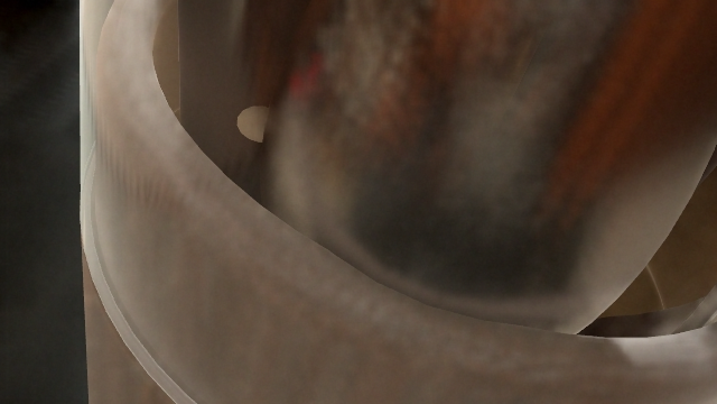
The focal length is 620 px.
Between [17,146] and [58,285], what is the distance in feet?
0.259

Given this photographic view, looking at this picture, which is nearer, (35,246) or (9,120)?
(35,246)

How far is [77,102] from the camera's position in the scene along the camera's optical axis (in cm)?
29.8

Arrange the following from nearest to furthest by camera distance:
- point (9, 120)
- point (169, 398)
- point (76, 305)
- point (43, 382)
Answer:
point (169, 398), point (43, 382), point (76, 305), point (9, 120)

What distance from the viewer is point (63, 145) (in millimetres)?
275

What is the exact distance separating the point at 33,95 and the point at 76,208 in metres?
0.077

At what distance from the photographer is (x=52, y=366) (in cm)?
20.1

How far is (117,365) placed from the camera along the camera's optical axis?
3.23 inches

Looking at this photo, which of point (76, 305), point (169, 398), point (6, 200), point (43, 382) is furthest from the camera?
point (6, 200)

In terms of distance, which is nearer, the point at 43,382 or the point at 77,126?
the point at 43,382

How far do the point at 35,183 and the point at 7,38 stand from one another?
0.360 feet

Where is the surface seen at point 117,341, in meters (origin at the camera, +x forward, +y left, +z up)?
(0.079, 0.031, -0.018)

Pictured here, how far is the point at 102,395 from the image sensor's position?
0.312 feet

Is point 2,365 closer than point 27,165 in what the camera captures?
Yes

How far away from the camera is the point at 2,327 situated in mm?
206

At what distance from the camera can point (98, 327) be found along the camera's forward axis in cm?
8.6

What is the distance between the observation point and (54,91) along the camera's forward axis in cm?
29.9

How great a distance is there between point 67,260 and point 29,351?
0.040 metres

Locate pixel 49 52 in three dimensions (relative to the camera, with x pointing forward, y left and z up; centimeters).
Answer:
(32.0, 15.9, 7.7)

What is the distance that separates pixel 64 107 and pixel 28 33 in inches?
2.58

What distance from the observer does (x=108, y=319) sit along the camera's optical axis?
7.9 centimetres

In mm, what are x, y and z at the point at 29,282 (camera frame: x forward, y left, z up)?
(221, 117, -29)
